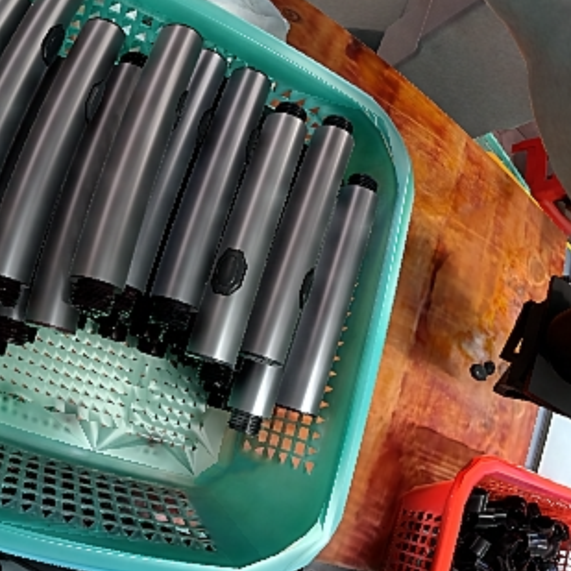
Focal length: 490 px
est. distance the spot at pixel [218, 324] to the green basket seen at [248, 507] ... 125 mm
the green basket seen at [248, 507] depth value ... 277 mm
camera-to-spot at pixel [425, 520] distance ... 352 mm
